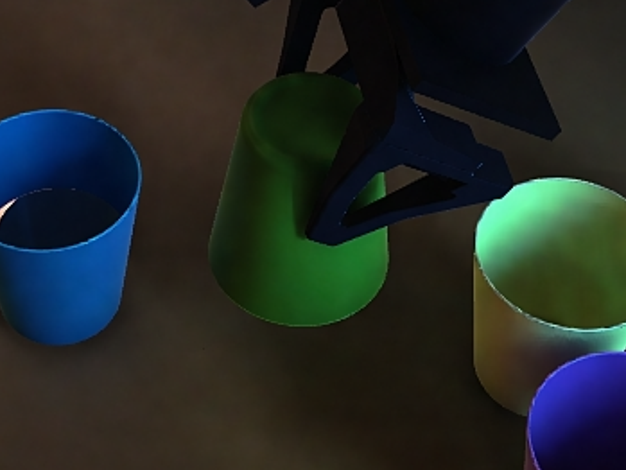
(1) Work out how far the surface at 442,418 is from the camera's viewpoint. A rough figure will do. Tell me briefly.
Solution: 26 in, roughly.
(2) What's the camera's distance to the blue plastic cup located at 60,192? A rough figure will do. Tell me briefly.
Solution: That's 26 in.
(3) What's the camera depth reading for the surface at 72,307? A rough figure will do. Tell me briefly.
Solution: Roughly 25 in.
